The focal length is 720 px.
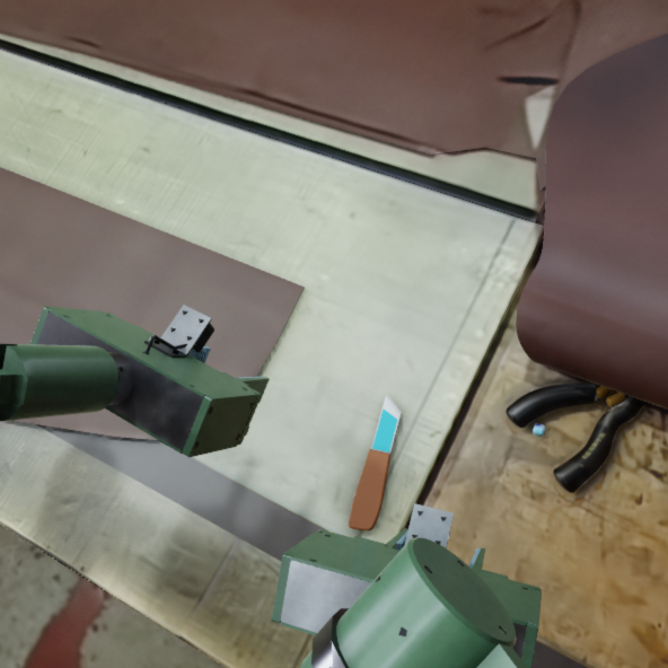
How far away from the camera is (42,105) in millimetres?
1035

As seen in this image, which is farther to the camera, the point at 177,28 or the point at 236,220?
the point at 177,28

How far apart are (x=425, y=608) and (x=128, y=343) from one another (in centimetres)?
32.6

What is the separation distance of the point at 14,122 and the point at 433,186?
0.618 m

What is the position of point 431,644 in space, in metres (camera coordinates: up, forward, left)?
(-0.110, 0.253, -0.034)

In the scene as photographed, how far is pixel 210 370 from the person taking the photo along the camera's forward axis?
0.533m

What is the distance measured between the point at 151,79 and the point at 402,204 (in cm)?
42.6

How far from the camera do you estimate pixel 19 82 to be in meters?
1.062

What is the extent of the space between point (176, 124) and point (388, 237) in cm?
35.1

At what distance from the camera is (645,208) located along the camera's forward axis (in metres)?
0.784

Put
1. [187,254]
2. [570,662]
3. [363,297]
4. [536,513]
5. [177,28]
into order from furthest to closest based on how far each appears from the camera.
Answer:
[177,28]
[187,254]
[363,297]
[536,513]
[570,662]

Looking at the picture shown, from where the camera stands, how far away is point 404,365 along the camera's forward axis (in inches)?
30.58

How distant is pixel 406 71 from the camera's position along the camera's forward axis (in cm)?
92.4

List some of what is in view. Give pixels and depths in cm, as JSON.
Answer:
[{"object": "pale green cutting mat", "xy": [412, 248], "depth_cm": 82.8}, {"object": "long flat grey strip", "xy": [280, 533], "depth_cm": 73.2}, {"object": "brown-handled knife", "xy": [375, 471], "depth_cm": 73.0}, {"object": "black-handled pliers", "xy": [585, 467], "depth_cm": 70.0}]

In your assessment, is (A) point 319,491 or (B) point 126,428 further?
(B) point 126,428

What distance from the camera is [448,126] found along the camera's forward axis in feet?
2.882

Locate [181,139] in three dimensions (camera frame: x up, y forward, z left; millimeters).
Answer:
(260, 961, 204)

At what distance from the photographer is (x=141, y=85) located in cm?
101.5
